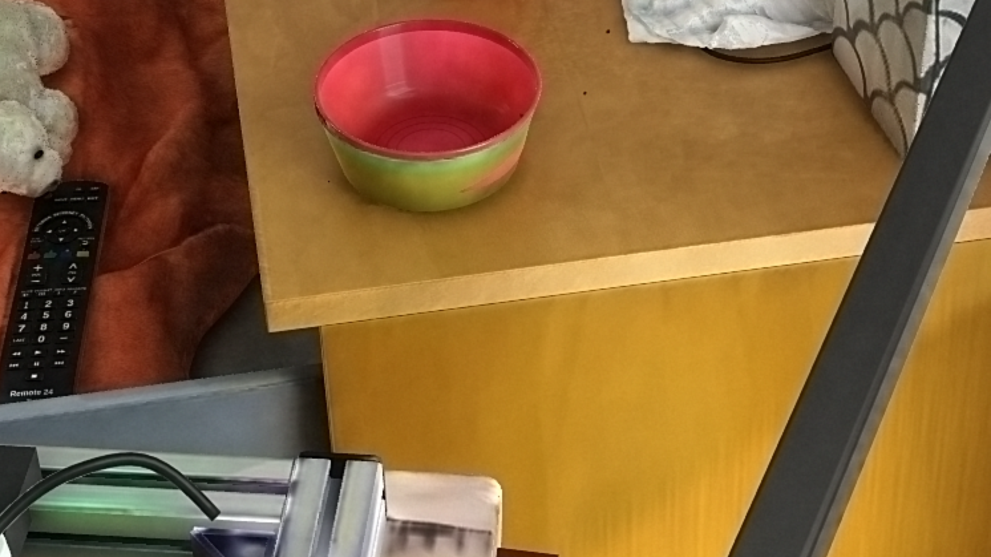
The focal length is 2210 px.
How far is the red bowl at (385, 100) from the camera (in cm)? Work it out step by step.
True size ≈ 12.1 cm
Edge pixels: (314, 89), (540, 89)
Apparent size = 540 − 314 = 226 px
Distance from the camera = focal length × true size / apparent size = 2210 × 12.1 / 226 = 118.3 cm
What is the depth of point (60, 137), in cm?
151.5
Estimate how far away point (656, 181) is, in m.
1.179
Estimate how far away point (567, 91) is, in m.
1.249
